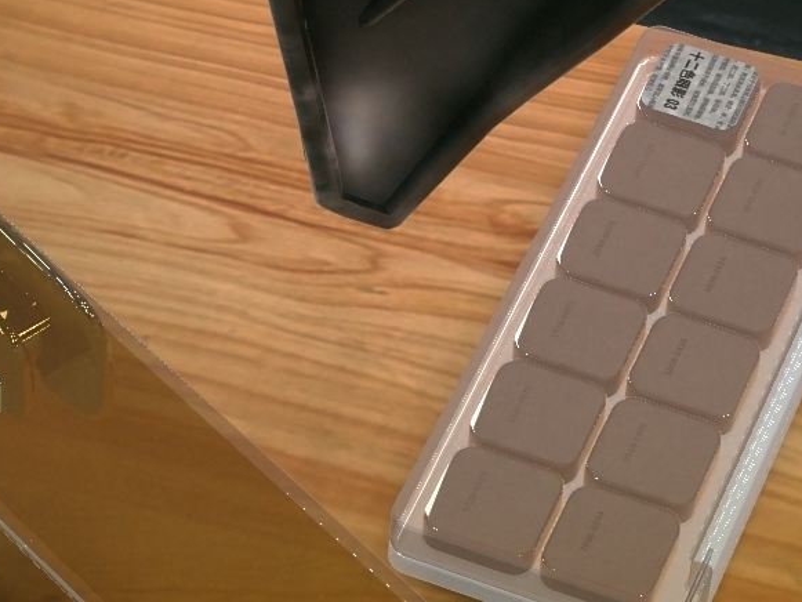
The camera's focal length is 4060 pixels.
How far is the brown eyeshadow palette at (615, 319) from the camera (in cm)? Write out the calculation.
True size: about 5.4 cm
Opposite edges: (515, 275), (800, 402)
Size in the image = sqrt((800 - 515)^2 + (402 - 275)^2) = 312 px
Distance = focal length * true size / size in the image = 4060 * 5.4 / 312 = 70.3 cm
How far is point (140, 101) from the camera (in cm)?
74.0
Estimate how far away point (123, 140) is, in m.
0.733
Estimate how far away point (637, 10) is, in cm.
51.5
